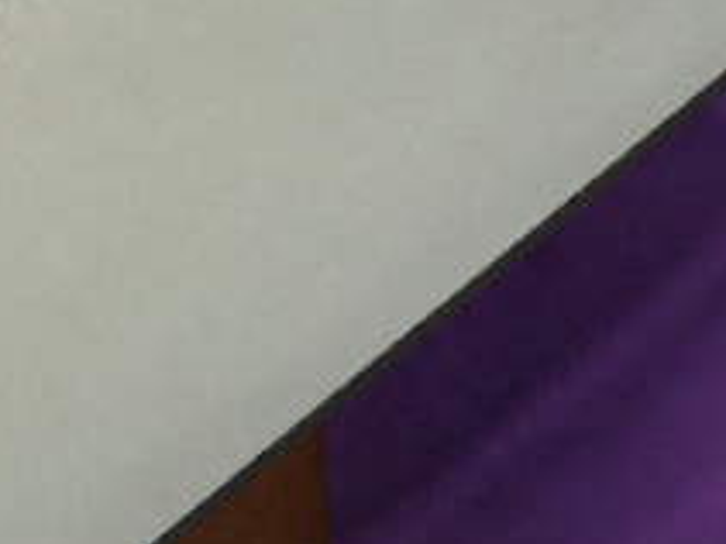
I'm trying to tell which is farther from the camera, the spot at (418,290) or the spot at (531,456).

The spot at (531,456).

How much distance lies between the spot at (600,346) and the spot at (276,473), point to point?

Around 154 mm.

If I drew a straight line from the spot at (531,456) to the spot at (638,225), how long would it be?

Around 98 mm.

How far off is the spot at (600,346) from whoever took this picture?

Around 502 mm.

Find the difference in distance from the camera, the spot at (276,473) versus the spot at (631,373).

Around 87 mm.

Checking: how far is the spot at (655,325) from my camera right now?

Around 492 mm.

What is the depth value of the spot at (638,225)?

Around 519 mm.

